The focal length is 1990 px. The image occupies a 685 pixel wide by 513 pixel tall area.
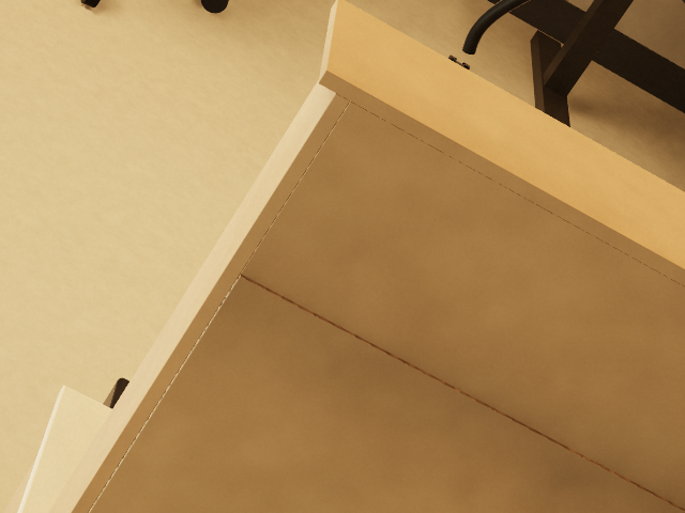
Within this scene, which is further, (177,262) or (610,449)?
(177,262)

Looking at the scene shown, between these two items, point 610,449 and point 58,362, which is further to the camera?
point 58,362

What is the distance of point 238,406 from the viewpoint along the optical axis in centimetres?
115.8

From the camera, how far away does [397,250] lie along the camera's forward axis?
43.63 inches

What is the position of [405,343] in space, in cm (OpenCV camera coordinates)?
(3.6, 5.0, 113.6)

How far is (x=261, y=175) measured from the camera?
1.167m

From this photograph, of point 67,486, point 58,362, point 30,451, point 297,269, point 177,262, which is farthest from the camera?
point 177,262

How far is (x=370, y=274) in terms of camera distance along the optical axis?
1116 mm

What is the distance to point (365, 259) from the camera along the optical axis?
3.648ft

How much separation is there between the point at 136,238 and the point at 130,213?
0.072 meters

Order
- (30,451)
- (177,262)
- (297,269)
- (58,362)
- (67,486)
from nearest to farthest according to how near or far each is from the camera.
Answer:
(297,269), (67,486), (30,451), (58,362), (177,262)

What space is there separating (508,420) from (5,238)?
6.267 ft

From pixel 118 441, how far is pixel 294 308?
143 millimetres

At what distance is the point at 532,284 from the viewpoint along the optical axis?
1114 mm

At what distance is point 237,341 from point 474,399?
141mm

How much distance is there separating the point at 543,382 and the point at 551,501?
0.266 ft

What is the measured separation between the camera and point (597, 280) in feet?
3.642

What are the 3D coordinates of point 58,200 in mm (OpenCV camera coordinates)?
(-448, -89, 3135)

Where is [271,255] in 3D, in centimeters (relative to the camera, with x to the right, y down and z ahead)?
(-4.0, 0.0, 111.4)

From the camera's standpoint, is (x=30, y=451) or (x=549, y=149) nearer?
(x=549, y=149)

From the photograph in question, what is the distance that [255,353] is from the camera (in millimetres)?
1141

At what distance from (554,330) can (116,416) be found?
0.286 m

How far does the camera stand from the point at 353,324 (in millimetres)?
1132
